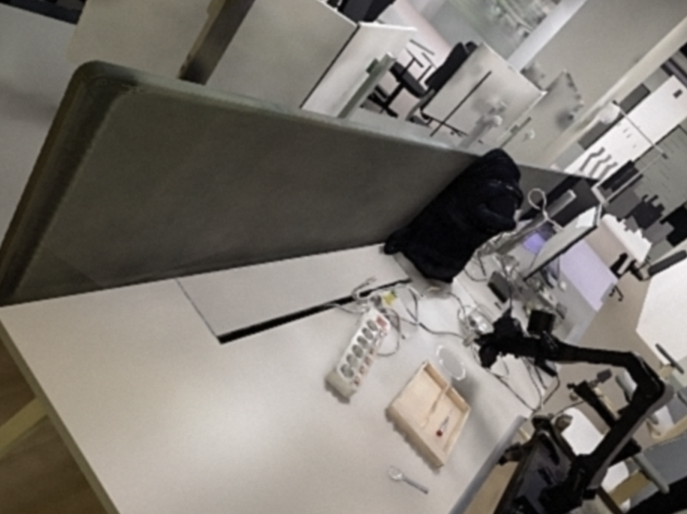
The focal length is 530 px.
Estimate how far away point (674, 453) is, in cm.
266.2
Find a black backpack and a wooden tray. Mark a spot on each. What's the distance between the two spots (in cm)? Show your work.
Black backpack: at (471, 195), depth ≈ 165.5 cm
Wooden tray: at (419, 397), depth ≈ 136.4 cm
Difference across the image ≈ 63.1 cm
Depth difference = 165.5 − 136.4 = 29.1 cm
Distance = √(difference across the image² + depth difference²) = √(63.1² + 29.1²) = 69.5 cm
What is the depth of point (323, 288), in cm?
138.1
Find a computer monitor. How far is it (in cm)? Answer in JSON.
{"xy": [551, 252], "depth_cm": 230.8}
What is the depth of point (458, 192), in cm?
168.1
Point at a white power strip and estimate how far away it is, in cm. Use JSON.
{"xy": [354, 363], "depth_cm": 122.0}
